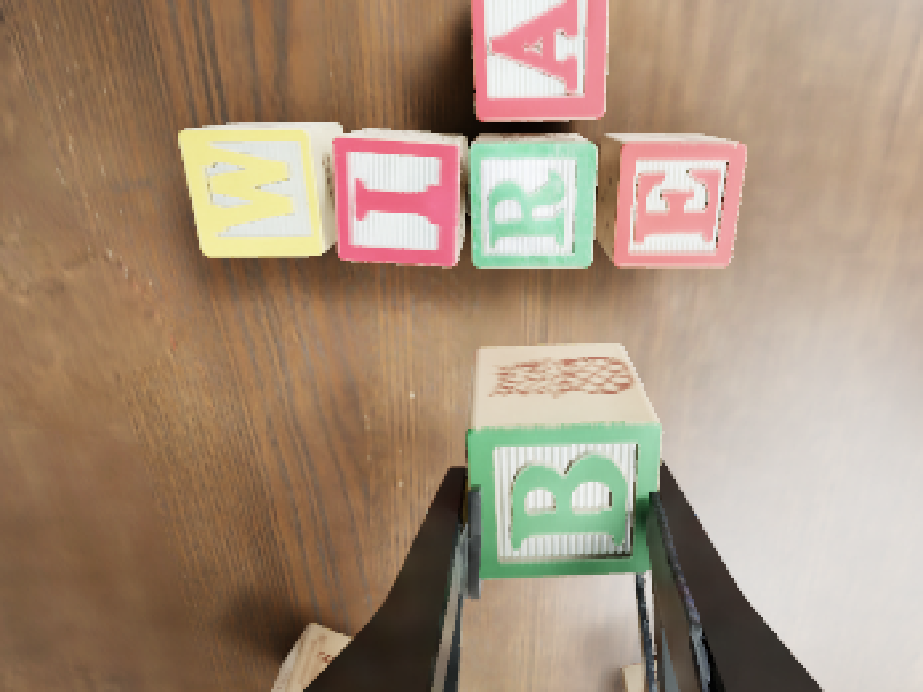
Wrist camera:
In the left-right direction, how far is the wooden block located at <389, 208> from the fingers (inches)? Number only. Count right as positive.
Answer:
-1.4
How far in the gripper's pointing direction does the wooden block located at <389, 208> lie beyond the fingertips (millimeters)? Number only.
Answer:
58
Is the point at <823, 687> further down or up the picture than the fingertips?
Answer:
down
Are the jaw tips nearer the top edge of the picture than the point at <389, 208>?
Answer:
no
